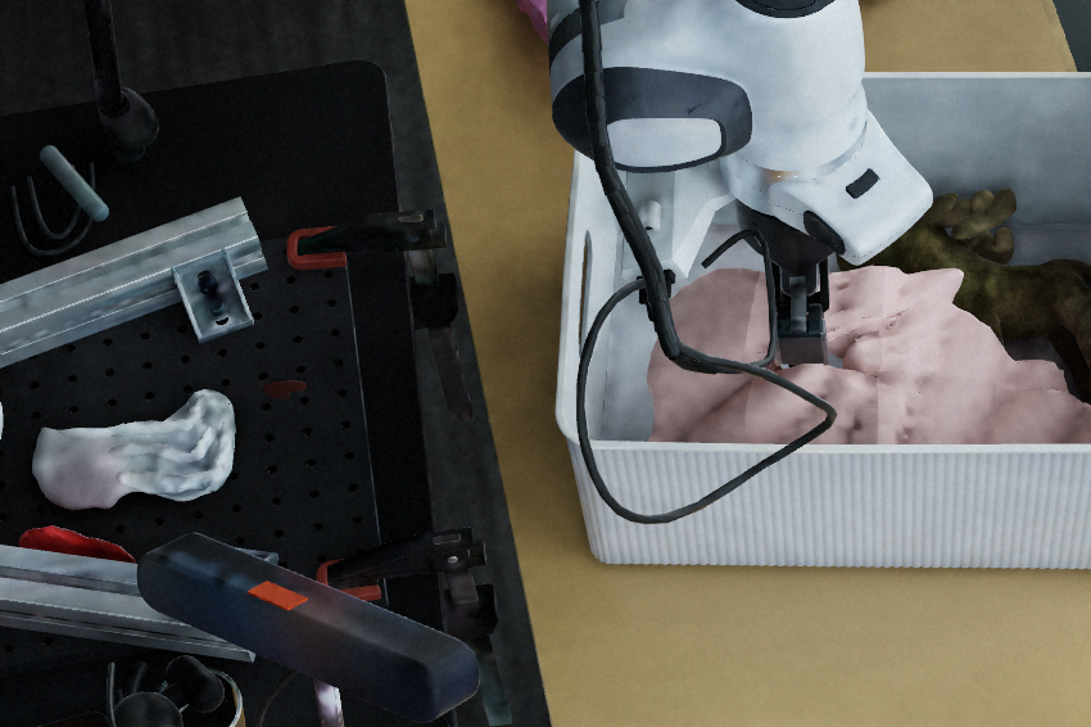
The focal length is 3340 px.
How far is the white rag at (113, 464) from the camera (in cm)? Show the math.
Real size ≈ 13.1 cm
Edge pixels: (38, 482), (234, 436)
Size in the image = √((234 − 38)² + (482 − 436)²) = 201 px
Distance = focal length × real size / size in the image = 3340 × 13.1 / 201 = 217.7 cm
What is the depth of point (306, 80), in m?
2.390
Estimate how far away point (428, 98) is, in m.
2.389
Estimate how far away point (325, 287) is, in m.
2.268
